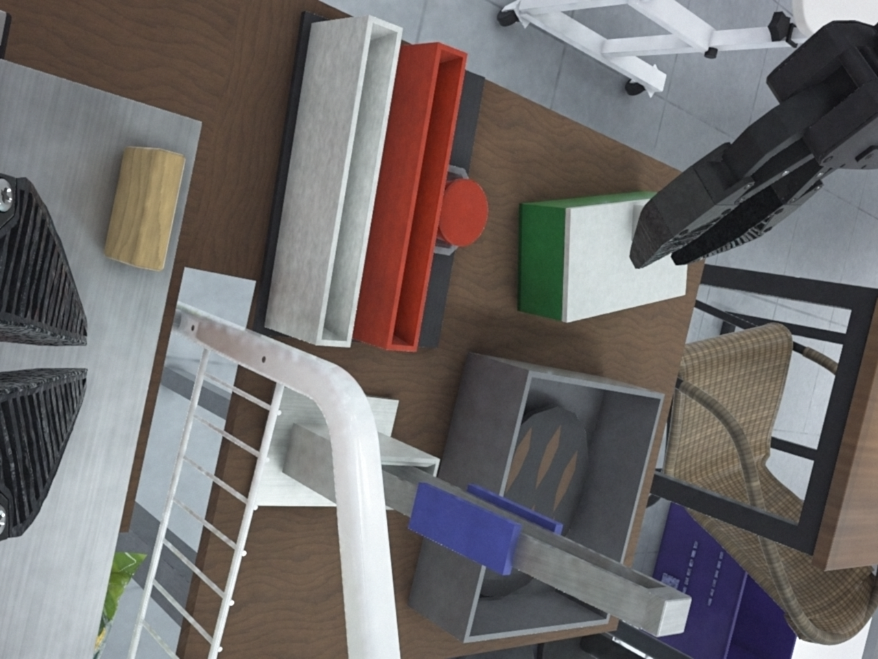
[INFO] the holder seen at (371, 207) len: 16.7 cm.
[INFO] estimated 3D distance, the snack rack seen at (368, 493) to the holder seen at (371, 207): 16.9 cm.
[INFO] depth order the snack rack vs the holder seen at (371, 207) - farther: The holder.
